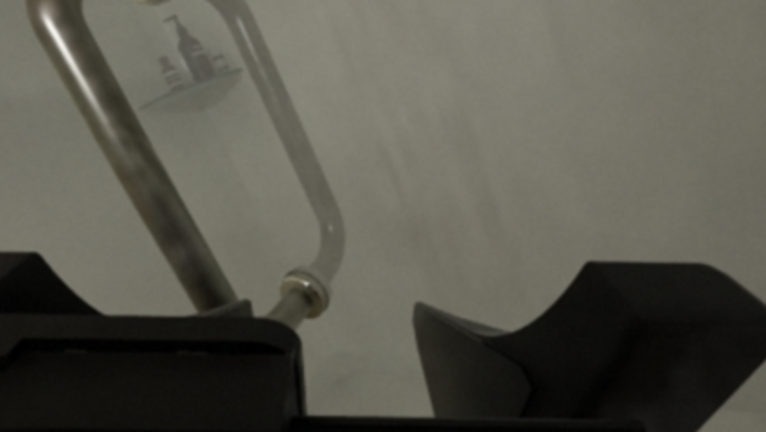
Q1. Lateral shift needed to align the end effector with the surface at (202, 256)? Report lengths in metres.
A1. 0.061 metres left

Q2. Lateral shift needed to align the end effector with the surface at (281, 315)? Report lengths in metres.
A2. 0.031 metres left

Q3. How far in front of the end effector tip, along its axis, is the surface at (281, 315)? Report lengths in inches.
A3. 1.0 inches

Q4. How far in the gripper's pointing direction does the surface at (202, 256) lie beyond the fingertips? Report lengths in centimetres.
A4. 1.6 centimetres

